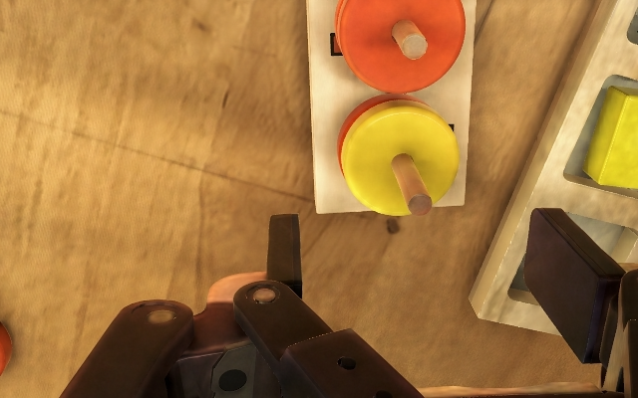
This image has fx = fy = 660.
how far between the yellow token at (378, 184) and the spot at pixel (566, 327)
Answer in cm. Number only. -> 7.9
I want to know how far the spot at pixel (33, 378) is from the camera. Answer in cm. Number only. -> 27.1
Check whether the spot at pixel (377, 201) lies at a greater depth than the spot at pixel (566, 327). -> yes
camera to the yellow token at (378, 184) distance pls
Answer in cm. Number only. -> 20.9
